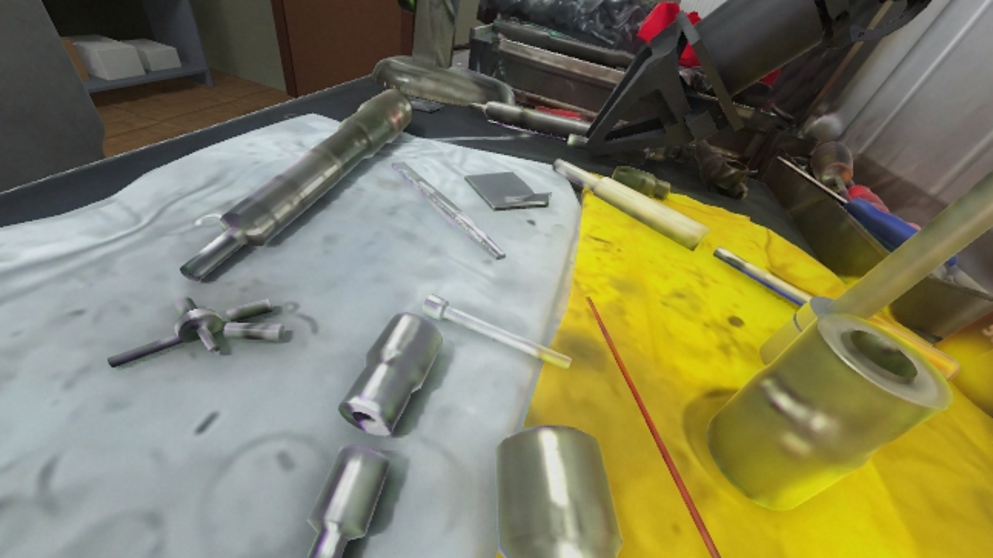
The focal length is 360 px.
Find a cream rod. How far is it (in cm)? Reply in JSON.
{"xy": [661, 223], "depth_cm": 23.3}
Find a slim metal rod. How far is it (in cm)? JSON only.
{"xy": [434, 303], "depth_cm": 14.2}
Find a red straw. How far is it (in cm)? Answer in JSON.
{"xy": [695, 512], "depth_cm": 10.6}
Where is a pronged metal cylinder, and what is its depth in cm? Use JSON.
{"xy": [557, 554], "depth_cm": 7.4}
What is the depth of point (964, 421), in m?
0.163
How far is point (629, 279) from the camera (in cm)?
19.0
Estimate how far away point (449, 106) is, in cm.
36.2
